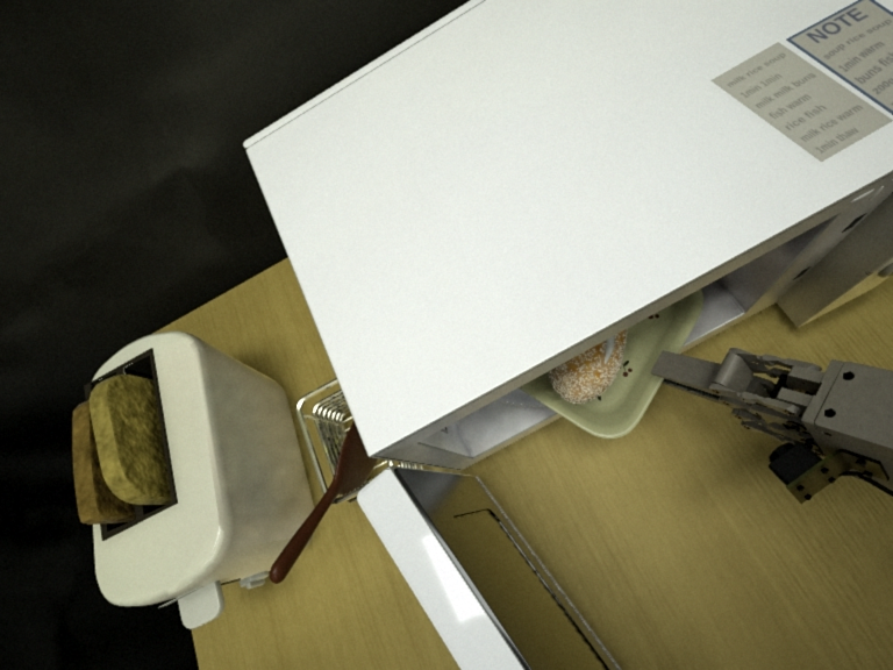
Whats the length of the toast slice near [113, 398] 10.8 cm
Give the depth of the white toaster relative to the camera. 40.7 cm
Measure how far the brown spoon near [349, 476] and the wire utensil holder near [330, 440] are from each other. 6.5 cm
